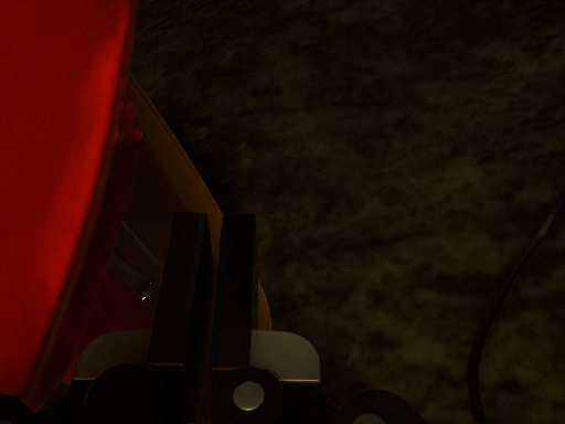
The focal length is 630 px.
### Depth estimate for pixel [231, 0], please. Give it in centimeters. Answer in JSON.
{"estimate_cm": 61.8}

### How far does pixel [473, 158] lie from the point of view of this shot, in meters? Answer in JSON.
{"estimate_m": 0.406}

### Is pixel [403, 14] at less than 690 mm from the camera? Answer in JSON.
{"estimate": true}

